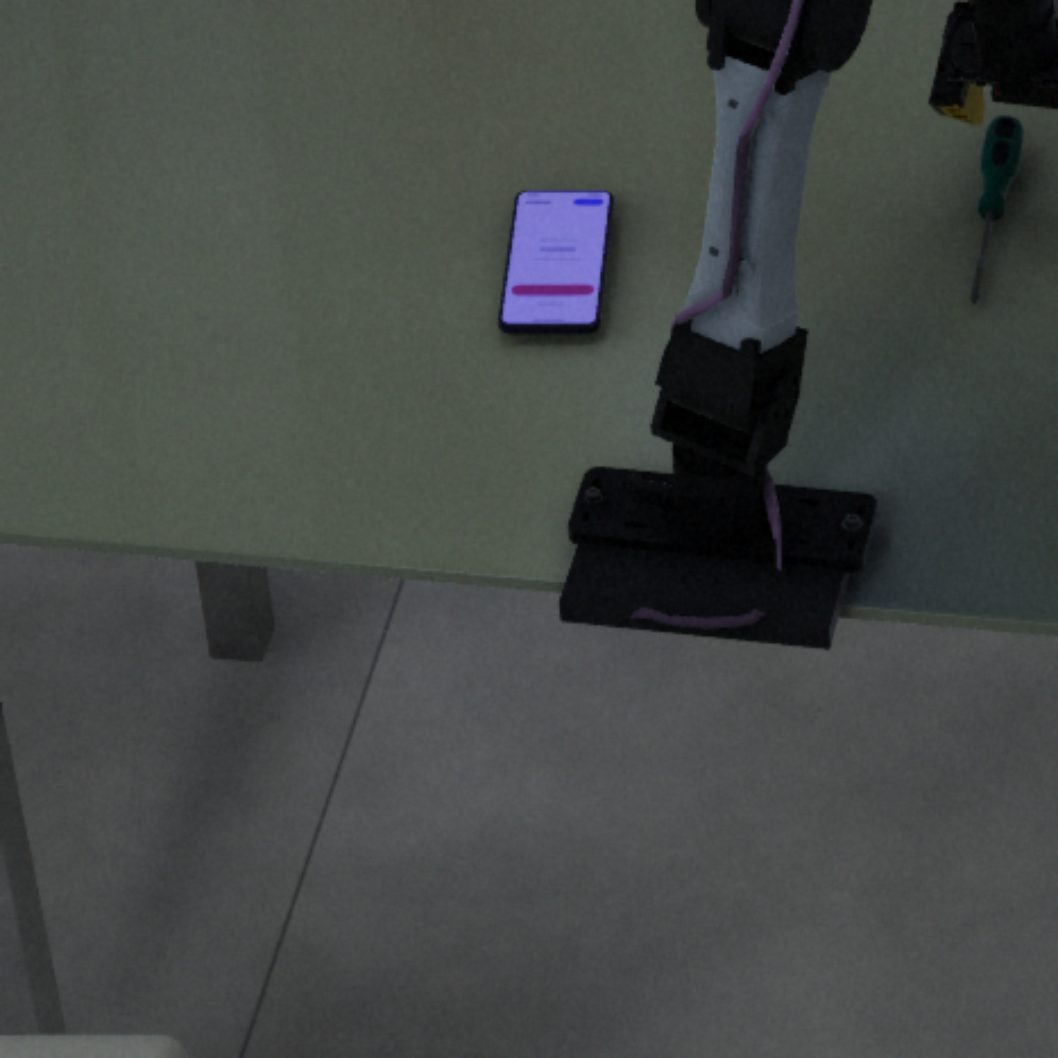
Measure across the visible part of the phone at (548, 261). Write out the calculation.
True size ≈ 7.4 cm
Opposite edges: (507, 257), (607, 268)
Size in the image = √((607 − 507)² + (268 − 257)²) = 101 px
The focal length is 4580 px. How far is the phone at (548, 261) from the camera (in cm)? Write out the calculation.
Distance from the camera = focal length × true size / size in the image = 4580 × 7.4 / 101 = 335.6 cm
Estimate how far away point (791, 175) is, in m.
2.914
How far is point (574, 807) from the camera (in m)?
3.955
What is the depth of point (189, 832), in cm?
395.1
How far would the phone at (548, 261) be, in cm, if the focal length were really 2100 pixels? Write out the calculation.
Distance from the camera = focal length × true size / size in the image = 2100 × 7.4 / 101 = 153.9 cm
